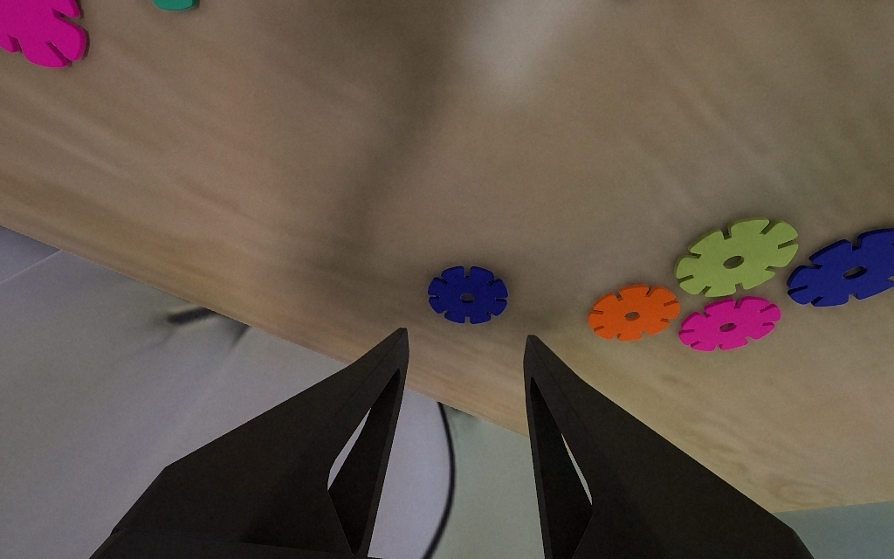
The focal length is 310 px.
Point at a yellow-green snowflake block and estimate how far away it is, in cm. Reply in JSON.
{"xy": [740, 238], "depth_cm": 9.8}
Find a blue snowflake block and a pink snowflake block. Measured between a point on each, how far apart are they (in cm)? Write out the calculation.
Blue snowflake block: at (464, 284), depth ~ 12.3 cm
Pink snowflake block: at (759, 311), depth ~ 11.8 cm
Gap in the image plane ~ 11.2 cm
Depth gap = 12.3 - 11.8 = 0.5 cm
Total distance = sqrt(gap in the image plane**2 + depth gap**2) = sqrt(11.2**2 + 0.5**2) = 11.2 cm
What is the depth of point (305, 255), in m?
0.124
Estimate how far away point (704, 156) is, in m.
0.085
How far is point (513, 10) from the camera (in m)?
0.068
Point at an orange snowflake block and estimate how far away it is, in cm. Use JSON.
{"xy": [656, 302], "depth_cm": 12.0}
